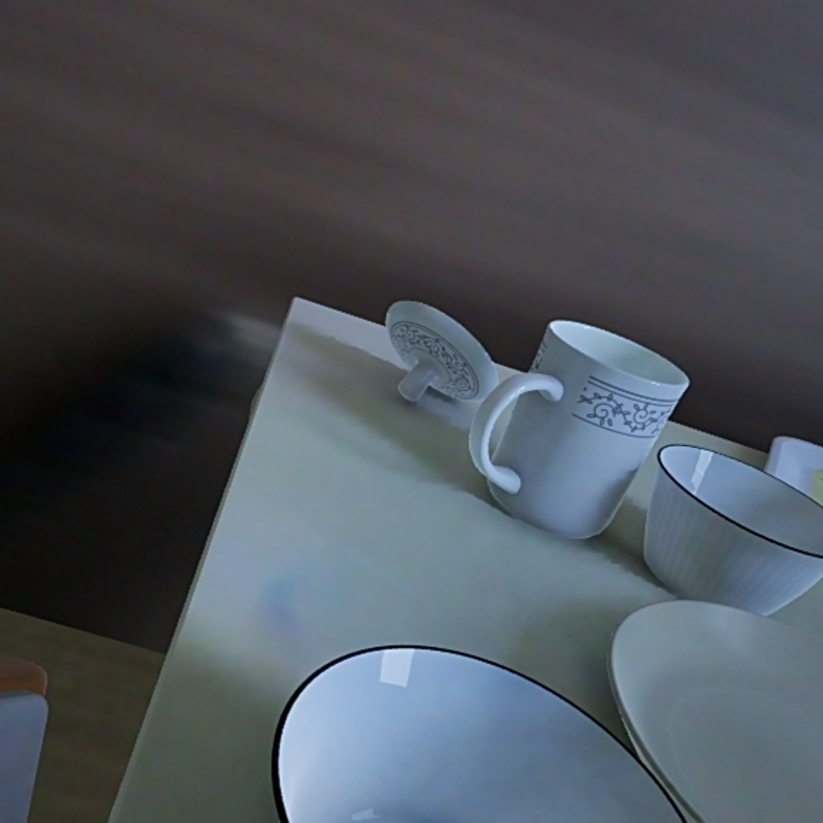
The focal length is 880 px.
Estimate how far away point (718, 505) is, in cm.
53.0
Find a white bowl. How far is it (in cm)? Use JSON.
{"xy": [697, 492], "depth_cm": 52.8}
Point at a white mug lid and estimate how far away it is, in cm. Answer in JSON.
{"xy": [465, 364], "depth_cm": 57.6}
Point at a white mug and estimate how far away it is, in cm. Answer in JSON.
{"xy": [559, 437], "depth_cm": 46.6}
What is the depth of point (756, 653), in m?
0.41
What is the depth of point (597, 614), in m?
0.43
